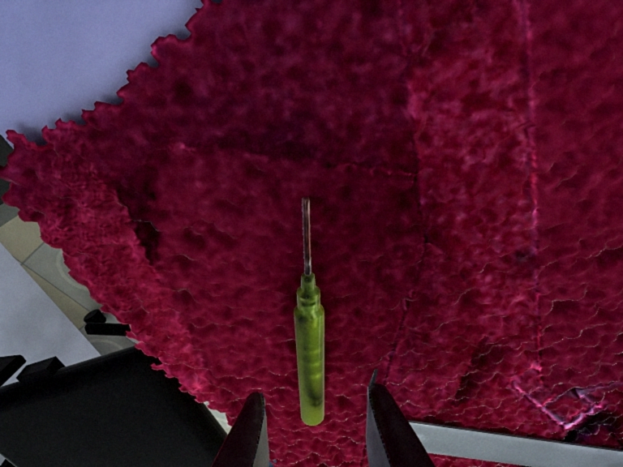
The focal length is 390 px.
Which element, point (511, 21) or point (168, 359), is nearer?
point (511, 21)

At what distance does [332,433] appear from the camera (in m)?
0.147

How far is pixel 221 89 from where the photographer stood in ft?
0.289

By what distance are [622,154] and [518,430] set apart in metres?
0.107

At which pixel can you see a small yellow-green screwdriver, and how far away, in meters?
[304, 337], 0.112 meters

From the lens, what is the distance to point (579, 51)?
85 mm

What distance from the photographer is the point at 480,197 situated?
0.333ft

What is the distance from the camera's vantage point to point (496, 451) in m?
0.148

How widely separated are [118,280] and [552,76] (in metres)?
0.124

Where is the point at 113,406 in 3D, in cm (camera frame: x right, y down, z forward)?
(-36.8, 32.1, 71.8)

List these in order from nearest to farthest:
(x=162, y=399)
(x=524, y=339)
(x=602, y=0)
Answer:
1. (x=602, y=0)
2. (x=524, y=339)
3. (x=162, y=399)

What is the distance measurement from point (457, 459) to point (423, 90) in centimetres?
14.4

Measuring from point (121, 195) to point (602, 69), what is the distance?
117 millimetres

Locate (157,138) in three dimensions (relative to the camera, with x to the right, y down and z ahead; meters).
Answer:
(-0.037, -0.023, 0.093)

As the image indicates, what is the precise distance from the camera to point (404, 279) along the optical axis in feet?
0.371

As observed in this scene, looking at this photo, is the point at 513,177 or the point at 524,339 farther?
the point at 524,339

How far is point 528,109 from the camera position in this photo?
0.091m

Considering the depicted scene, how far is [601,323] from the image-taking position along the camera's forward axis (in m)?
0.121
